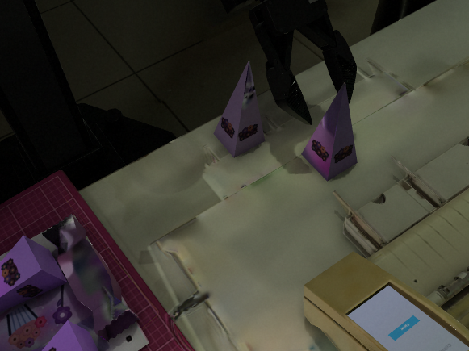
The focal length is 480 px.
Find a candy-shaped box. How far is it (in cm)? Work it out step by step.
Position in the image: (80, 258)
Opposite edges: (56, 224), (121, 332)
Size in pixels = √((121 - 56)² + (332 - 224)²) = 126 px
Physical size ≈ 15.6 cm
Depth = focal length × physical size / size in pixels = 480 × 15.6 / 126 = 59.4 cm
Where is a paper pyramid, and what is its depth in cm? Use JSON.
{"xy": [329, 156], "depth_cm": 65.2}
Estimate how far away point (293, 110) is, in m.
0.62
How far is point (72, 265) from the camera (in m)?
0.57
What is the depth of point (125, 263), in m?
0.62
